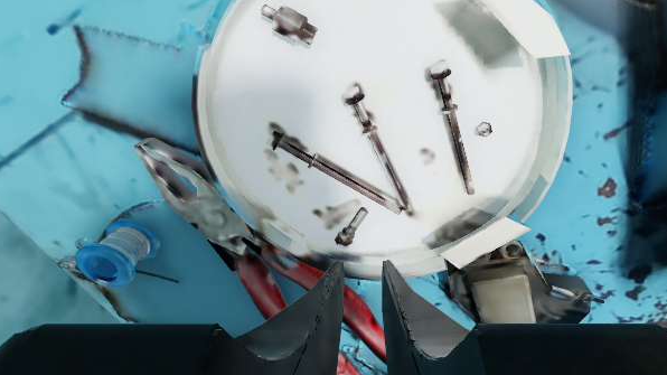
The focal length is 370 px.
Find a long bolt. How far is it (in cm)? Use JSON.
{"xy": [328, 170], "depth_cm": 18.7}
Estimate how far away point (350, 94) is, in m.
0.166
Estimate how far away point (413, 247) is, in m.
0.210
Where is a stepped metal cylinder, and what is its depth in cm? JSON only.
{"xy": [282, 19], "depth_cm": 15.3}
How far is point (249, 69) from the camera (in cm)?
17.5
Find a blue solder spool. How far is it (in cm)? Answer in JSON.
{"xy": [118, 265], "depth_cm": 19.8}
